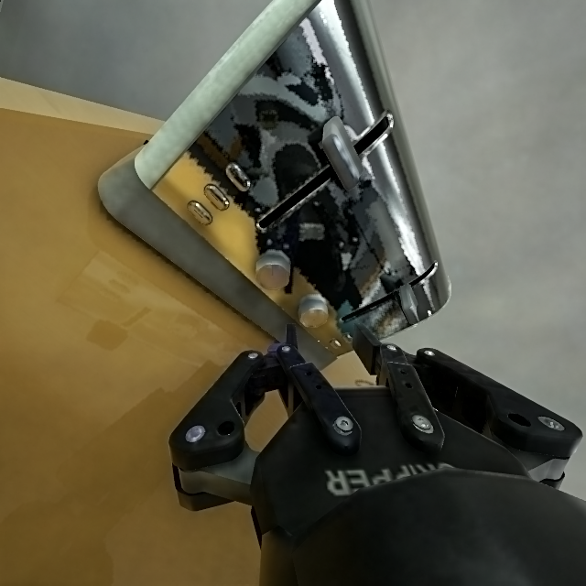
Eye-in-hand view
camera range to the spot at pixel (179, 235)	5.6 inches
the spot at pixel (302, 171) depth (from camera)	4.8 inches
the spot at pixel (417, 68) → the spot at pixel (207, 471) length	20.3 inches
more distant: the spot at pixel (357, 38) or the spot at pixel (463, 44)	the spot at pixel (463, 44)
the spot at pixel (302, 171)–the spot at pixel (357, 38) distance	2.3 inches
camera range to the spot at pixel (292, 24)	3.5 inches
